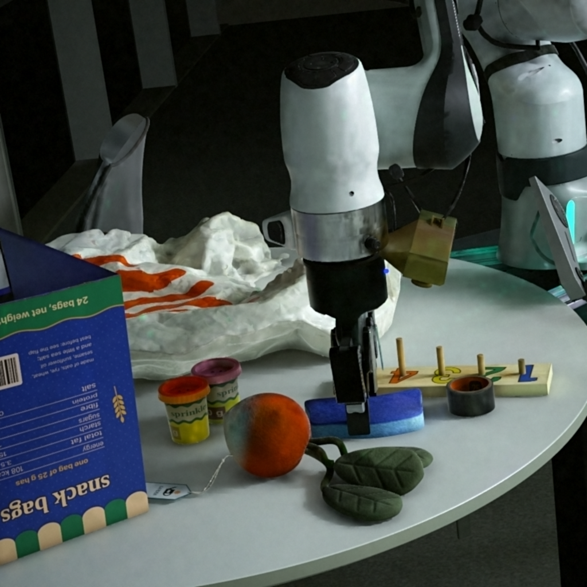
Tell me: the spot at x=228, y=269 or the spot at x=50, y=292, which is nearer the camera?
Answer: The spot at x=50, y=292
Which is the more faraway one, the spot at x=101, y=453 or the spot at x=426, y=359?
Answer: The spot at x=426, y=359
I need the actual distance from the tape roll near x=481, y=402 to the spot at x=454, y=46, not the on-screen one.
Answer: 0.34 m
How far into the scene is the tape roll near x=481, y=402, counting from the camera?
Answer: 1.53 m
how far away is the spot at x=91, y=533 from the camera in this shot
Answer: 1.40 m
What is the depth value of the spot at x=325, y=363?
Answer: 1.71 m
